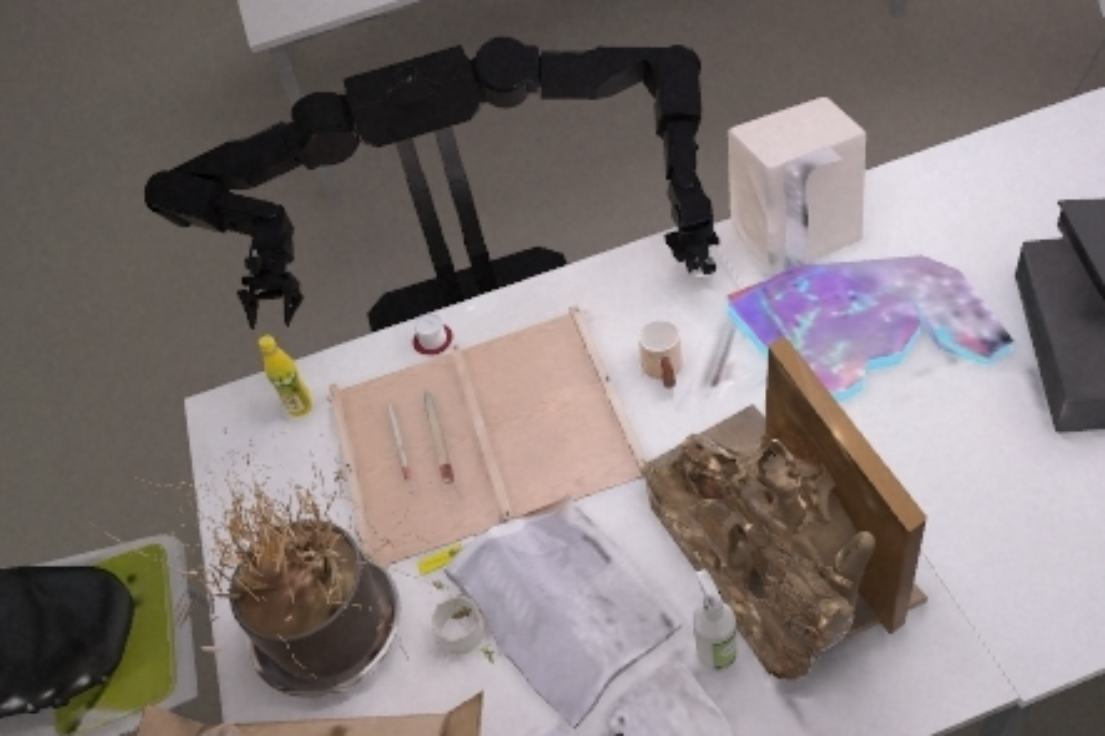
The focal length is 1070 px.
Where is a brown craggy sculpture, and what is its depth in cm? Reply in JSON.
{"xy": [791, 517], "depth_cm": 161.1}
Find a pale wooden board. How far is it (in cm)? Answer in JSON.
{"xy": [562, 417], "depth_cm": 215.6}
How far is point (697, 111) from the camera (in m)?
2.181
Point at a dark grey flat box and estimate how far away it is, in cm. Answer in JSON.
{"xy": [1066, 333], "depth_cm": 199.2}
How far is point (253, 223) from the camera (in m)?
2.191
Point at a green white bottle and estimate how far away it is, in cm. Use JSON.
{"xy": [709, 652], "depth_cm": 170.1}
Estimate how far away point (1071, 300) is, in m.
2.040
